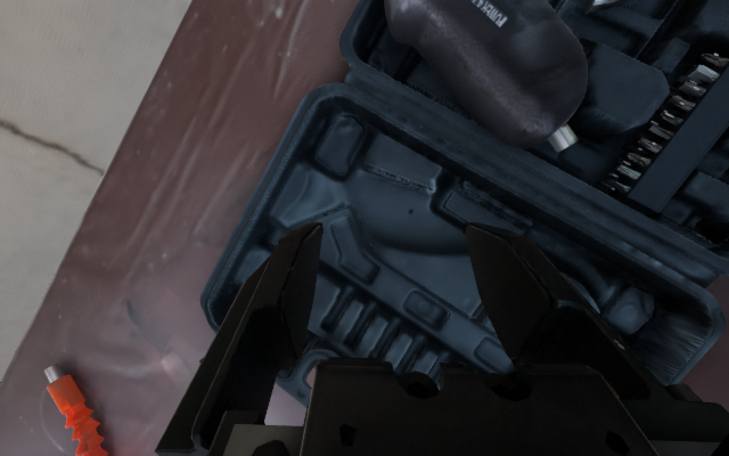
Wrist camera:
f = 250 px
What's the distance from my viewpoint to the orange flexible shaft at (58, 391)?
a) 145 millimetres
b) 59 millimetres
c) 226 millimetres
d) 93 millimetres
c)
how far between the surface at (687, 153) and the surface at (507, 238)
a) 133 millimetres
b) 69 millimetres
a)
Answer this for the image: the surface at (218, 112) closer to the camera than the grey bit holder strip at (677, 153)?
a) No
b) Yes
a)
Depth of the surface at (128, 219) minus depth of the surface at (687, 153)?
a) 64 millimetres
b) 92 millimetres
b)
Which is the closer of the two, the surface at (507, 238) or the surface at (178, 169)?
a) the surface at (178, 169)
b) the surface at (507, 238)
b)
